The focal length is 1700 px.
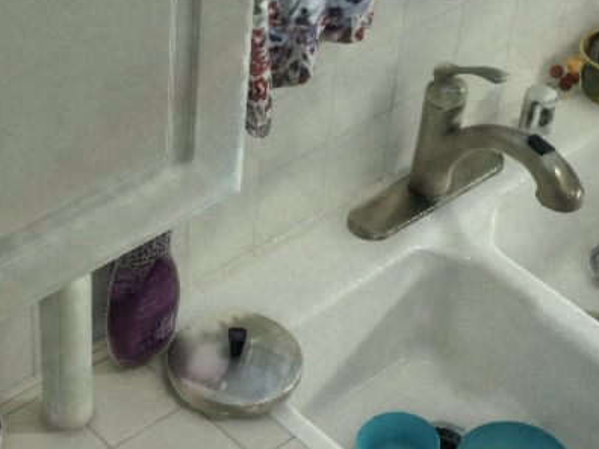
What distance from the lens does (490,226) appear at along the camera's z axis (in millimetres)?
2191

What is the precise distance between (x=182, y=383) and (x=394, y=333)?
15.94 inches

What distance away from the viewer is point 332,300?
6.695ft

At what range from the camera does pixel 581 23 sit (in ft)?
7.740

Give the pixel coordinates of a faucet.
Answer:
[442,133]

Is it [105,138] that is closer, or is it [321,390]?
[105,138]

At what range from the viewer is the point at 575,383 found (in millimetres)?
2084

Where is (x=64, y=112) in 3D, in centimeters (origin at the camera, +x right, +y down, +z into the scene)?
(-16.7, -8.0, 120.5)

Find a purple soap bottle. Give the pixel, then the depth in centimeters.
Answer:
(130, 312), 184.6 centimeters

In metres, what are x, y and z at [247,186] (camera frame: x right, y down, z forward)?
(-0.061, -0.044, 1.995)

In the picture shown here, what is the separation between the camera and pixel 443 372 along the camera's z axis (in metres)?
2.227

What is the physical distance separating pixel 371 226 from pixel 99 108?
0.929 metres

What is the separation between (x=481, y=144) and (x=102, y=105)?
878 millimetres

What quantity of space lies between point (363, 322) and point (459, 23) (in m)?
0.391

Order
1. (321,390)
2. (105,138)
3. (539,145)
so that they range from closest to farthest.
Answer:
(105,138), (539,145), (321,390)

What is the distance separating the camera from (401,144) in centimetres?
219.2

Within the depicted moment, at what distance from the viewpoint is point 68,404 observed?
181.0 centimetres

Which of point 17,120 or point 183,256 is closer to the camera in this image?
point 17,120

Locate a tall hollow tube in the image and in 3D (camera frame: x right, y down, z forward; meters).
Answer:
(58, 369), at (-0.254, 0.153, 1.774)

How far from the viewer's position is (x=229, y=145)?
4.494 ft
